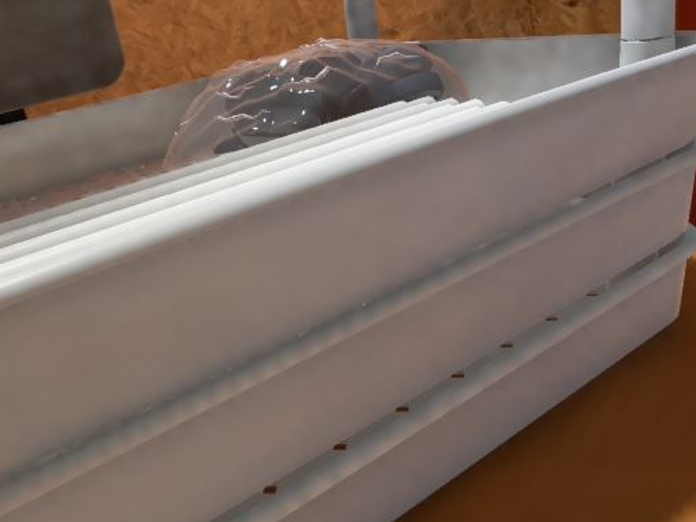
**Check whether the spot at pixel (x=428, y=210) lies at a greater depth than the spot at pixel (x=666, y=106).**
No

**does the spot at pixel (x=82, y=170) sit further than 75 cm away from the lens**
No

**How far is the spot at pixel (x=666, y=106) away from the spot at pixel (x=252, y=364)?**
Roughly 19.2 cm

